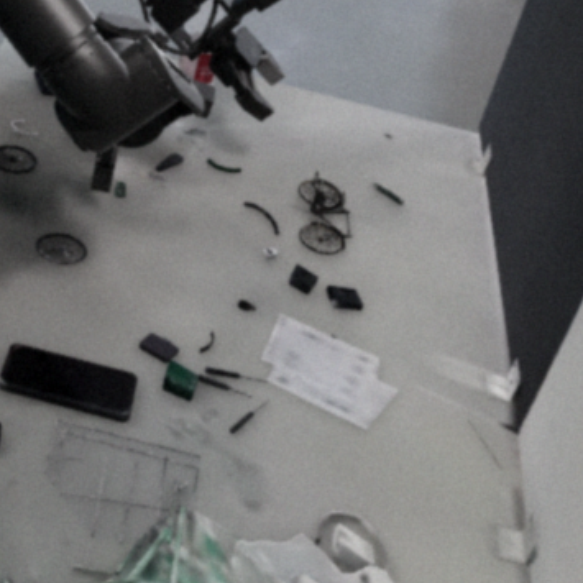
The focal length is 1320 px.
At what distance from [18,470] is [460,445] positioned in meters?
0.556

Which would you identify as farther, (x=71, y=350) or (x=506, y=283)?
(x=506, y=283)

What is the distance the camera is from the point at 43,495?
1.415 metres

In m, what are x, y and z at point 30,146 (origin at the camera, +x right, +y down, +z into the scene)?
(-0.386, -0.213, 1.940)

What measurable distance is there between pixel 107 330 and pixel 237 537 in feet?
1.164

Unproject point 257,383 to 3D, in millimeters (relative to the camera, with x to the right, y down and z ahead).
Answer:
(-43, 115, 1650)

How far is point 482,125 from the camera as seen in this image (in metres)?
2.324

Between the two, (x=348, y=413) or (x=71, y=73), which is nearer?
(x=71, y=73)

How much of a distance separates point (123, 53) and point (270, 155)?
73.2 centimetres

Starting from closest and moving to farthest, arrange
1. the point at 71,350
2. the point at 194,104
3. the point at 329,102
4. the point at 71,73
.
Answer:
1. the point at 71,73
2. the point at 194,104
3. the point at 71,350
4. the point at 329,102

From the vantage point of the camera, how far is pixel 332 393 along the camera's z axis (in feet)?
5.475

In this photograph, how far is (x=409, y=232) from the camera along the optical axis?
2022 millimetres

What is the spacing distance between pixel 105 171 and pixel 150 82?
1.413 ft

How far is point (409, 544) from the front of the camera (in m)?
1.498

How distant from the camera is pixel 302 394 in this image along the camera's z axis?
1.652 meters

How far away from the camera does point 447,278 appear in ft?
6.392

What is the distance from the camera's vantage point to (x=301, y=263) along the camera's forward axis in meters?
1.882
